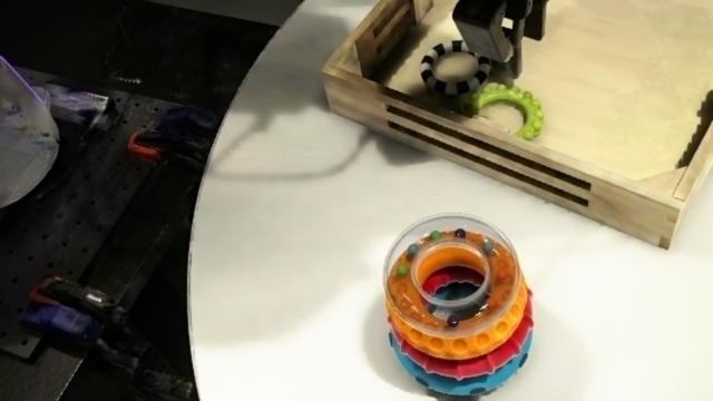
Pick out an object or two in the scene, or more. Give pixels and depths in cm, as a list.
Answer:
- clear ring (423, 311): 46.2 cm
- lime green ring (474, 107): 65.9 cm

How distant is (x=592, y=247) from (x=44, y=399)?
1.590 ft

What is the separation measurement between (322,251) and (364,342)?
8.6 centimetres

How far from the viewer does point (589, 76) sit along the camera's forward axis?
67.3cm

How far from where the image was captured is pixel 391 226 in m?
0.619

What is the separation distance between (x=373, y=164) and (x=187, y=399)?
27.4 cm

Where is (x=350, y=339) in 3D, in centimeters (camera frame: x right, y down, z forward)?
(-0.4, 9.9, 56.9)

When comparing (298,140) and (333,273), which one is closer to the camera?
(333,273)

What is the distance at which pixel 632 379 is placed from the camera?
521 millimetres

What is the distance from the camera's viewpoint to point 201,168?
0.821 meters

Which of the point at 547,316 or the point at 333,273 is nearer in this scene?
the point at 547,316

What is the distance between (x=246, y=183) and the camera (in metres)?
0.667

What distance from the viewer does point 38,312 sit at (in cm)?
69.5

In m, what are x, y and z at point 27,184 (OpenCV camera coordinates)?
(-0.324, -0.016, 0.783)

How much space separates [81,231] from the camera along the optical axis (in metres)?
0.784

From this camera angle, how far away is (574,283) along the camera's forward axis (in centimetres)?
56.7

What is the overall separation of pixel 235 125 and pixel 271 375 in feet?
0.801

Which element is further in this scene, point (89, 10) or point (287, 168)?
point (89, 10)
